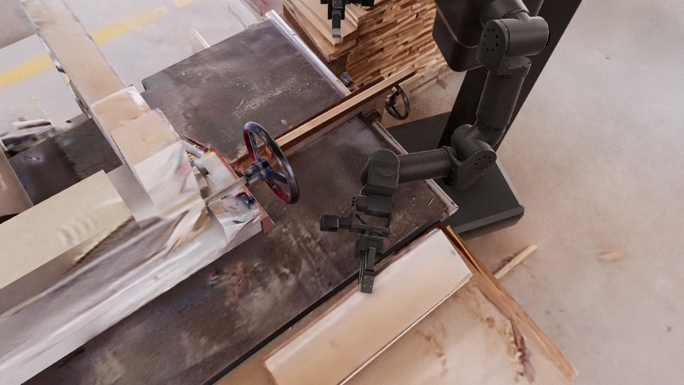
Could you check if the long wooden strip at 361,99 is closer to the camera than 100 cm? no
Distance from camera to the small handwheel at 391,103 minus distance to the black handwheel at 249,177: what is it? In centimetres, please. 49
Camera distance of the stacked wooden plank at 356,8? In centimetres, please. 200
Range to the surface at 404,1? In centimetres, please. 206
Which is closest to the camera between the surface at 373,143 and the surface at 380,312? surface at 380,312
When you look at this picture and think about how far things are from the camera, which would you say is nearer, the surface at 169,186 or the surface at 205,267? surface at 169,186
The surface at 277,344 — depth? In centimetres, please. 132
